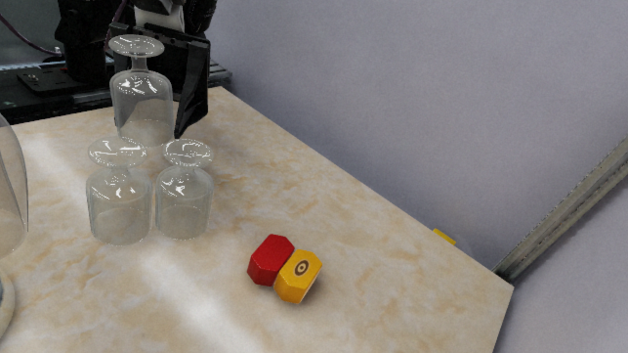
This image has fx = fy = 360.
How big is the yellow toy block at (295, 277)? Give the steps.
Real size ~ 7.2 cm
Opposite edges: (281, 299), (312, 252)
Size in pixels = sqrt((312 - 281)**2 + (299 - 252)**2) = 56 px
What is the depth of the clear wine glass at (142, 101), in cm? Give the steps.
Real size ~ 12.6 cm
Opposite edges: (134, 35), (148, 147)
Size in pixels = sqrt((148 - 134)**2 + (147 - 35)**2) = 113 px
Depth = focal length * real size / size in pixels = 360 * 12.6 / 113 = 40.1 cm
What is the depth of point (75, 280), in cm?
37.7
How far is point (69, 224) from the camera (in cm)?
42.6
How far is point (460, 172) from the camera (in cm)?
63.0
